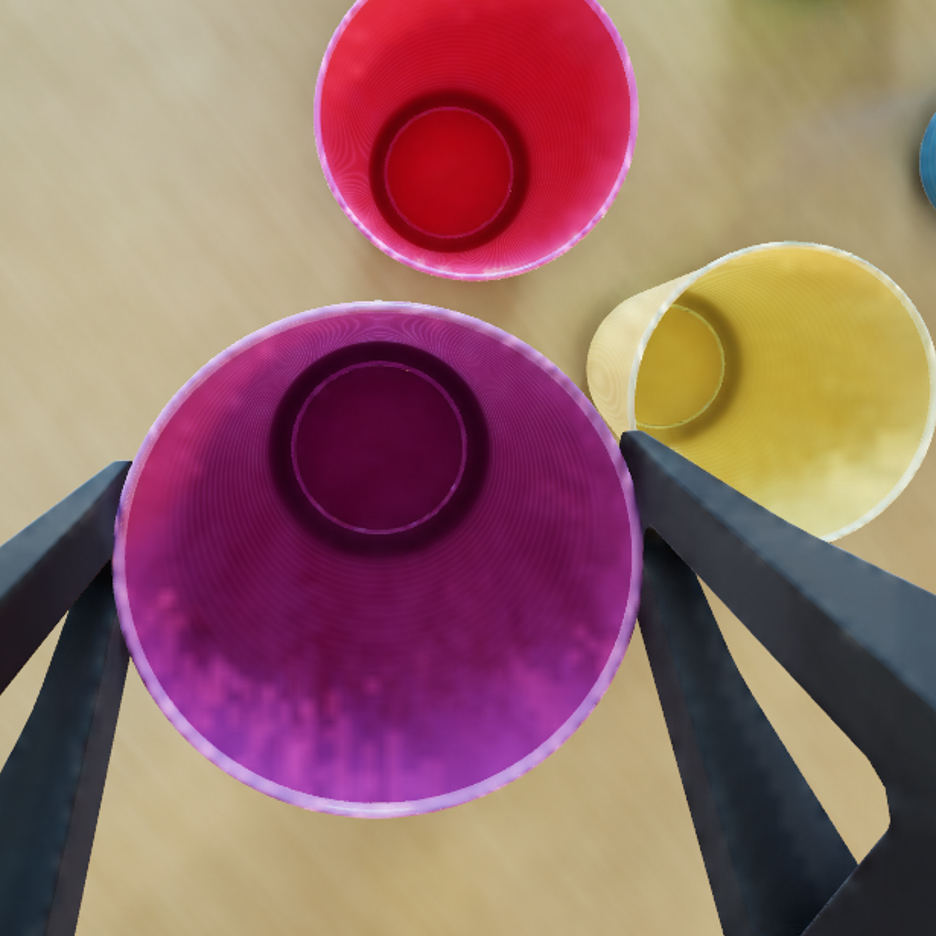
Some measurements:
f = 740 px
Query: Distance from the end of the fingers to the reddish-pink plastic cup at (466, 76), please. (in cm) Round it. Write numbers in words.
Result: sixteen centimetres
